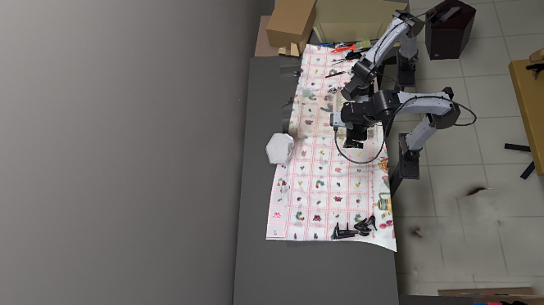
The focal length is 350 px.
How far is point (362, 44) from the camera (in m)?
1.77
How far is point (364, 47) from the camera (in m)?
1.76
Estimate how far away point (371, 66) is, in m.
1.30
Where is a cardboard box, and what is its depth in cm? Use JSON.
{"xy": [287, 31], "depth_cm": 172.0}
